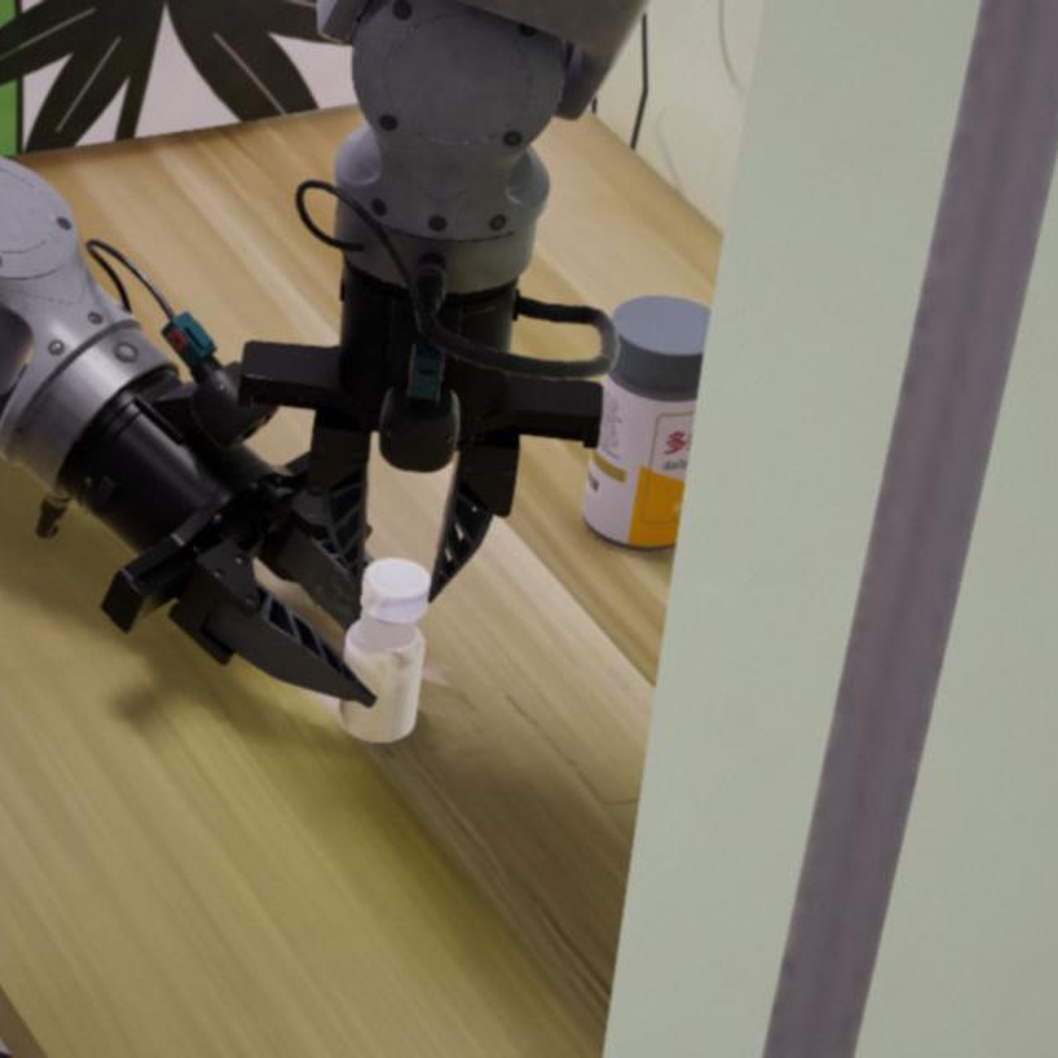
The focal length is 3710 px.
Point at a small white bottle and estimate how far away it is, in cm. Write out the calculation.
Position in the image: (381, 645)
Opposite edges: (354, 673), (419, 682)
Size in pixels = √((419 - 354)² + (682 - 673)²) = 66 px
Physical size ≈ 2.8 cm
Depth = focal length × physical size / size in pixels = 3710 × 2.8 / 66 = 157.4 cm
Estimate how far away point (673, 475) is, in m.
1.656
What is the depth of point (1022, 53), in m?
0.682
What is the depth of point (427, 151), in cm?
134.2
